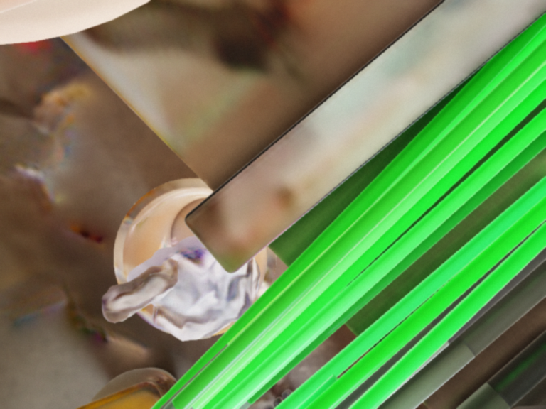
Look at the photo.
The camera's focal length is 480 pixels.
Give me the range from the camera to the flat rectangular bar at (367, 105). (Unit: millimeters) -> The camera is 168 mm from the flat rectangular bar at (367, 105).
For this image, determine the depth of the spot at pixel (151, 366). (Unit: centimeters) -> It's about 102.2 cm away.
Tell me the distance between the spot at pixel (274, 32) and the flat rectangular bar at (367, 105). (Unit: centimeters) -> ~4.9 cm
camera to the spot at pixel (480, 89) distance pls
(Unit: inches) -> 6.9 in from the camera.
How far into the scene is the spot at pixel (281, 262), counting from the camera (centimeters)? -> Estimated at 101.8 cm.
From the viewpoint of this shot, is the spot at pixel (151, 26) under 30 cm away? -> Yes.
